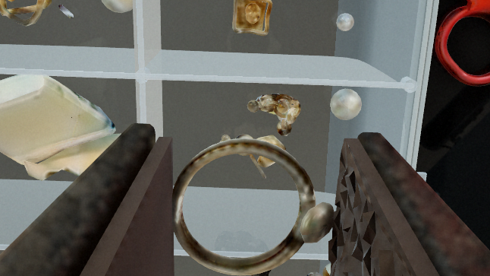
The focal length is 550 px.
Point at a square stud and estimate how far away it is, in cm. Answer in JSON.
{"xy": [249, 22], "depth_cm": 15.7}
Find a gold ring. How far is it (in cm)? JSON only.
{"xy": [312, 214], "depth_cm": 8.0}
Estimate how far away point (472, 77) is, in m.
0.165
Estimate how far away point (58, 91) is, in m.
0.143
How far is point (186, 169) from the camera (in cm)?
8.1
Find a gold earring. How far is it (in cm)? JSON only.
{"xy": [282, 112], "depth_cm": 16.5}
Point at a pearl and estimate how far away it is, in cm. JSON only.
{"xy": [350, 109], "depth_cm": 16.0}
